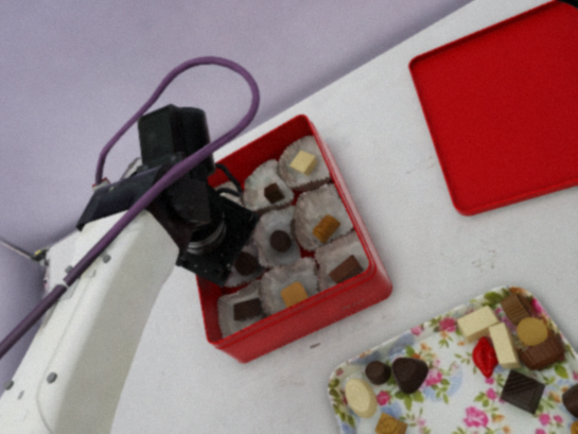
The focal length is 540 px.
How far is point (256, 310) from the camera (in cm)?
62.4
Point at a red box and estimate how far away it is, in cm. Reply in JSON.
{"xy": [328, 312], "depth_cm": 56.8}
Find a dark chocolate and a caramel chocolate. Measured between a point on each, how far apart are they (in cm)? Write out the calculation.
Dark chocolate: at (528, 395), depth ≈ 44.5 cm
Caramel chocolate: at (325, 231), depth ≈ 63.5 cm
Gap across the image ≈ 18.0 cm
Depth gap = 63.5 − 44.5 = 19.0 cm
Total distance = √(gap across the image² + depth gap²) = √(18.0² + 19.0²) = 26.2 cm
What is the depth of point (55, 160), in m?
0.81
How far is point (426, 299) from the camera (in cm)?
55.0
